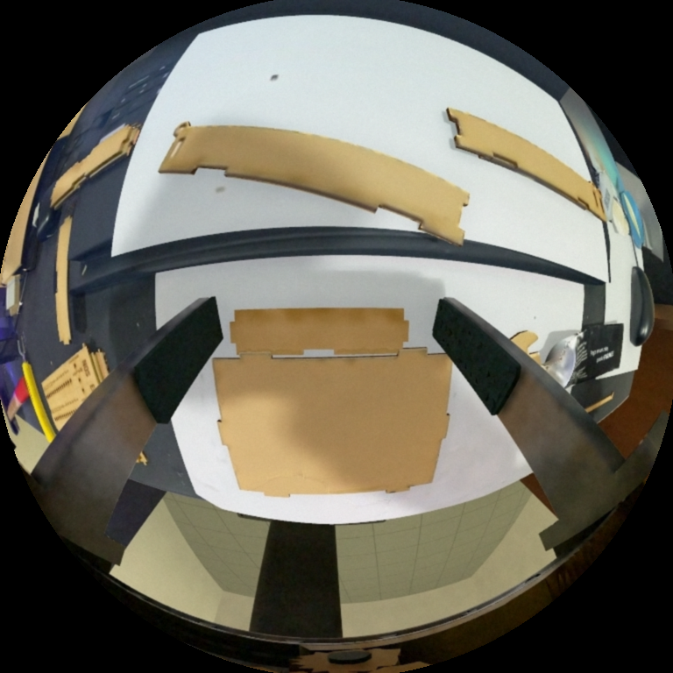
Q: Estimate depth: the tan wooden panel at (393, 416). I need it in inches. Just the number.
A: 4.4
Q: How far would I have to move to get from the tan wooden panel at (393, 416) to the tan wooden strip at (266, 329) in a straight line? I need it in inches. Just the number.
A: 2.9
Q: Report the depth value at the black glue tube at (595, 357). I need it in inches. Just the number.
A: 4.6
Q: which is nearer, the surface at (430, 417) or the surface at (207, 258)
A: surface at (207, 258)
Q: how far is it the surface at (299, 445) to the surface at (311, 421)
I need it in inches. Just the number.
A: 0.6
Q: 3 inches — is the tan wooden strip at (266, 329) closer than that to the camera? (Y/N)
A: N
